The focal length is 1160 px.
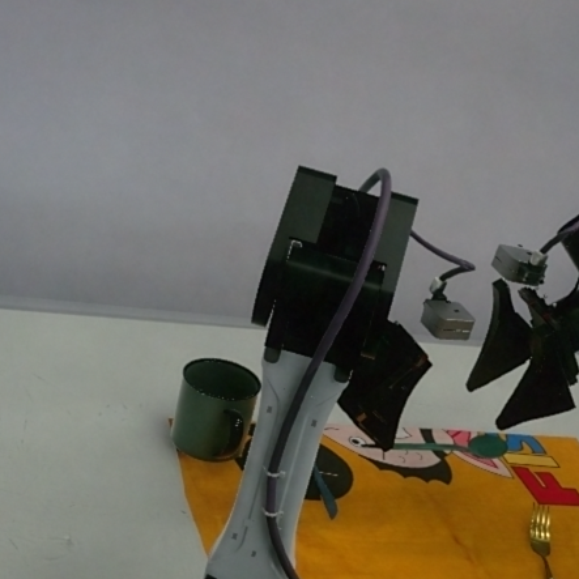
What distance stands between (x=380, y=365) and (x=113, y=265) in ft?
1.840

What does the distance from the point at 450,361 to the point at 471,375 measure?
457 mm

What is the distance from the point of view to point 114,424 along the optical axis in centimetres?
132.9

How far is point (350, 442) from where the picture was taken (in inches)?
55.55

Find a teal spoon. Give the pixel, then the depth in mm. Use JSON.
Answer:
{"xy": [494, 445], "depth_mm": 1282}

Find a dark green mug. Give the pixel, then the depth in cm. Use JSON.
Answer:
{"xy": [229, 386], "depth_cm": 134.9}

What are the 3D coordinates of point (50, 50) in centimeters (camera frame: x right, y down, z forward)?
(-29.1, -29.1, 142.8)

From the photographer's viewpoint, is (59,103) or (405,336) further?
(59,103)

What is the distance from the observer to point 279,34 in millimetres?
1491

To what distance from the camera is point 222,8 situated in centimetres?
145.8

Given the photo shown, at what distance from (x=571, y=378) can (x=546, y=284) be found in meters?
0.616

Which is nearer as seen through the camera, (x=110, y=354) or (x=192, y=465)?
(x=192, y=465)

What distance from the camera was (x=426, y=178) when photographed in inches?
64.55

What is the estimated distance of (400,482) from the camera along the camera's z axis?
1351mm

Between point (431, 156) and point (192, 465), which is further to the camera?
point (431, 156)

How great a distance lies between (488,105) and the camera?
5.288ft

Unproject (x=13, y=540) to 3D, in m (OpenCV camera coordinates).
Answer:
(-0.263, 0.239, 1.105)

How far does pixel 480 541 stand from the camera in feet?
4.197

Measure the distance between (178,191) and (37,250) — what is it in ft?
0.662
